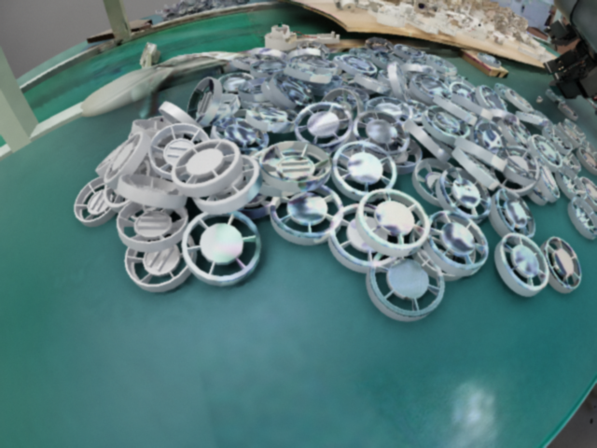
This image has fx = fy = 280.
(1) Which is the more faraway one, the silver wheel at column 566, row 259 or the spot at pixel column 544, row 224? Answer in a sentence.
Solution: Of the two, the silver wheel at column 566, row 259 and the spot at pixel column 544, row 224, the farther is the spot at pixel column 544, row 224.
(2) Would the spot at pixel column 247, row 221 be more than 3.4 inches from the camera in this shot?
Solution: Yes
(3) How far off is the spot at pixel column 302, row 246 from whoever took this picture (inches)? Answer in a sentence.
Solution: The camera is separated from the spot at pixel column 302, row 246 by 5.6 inches.
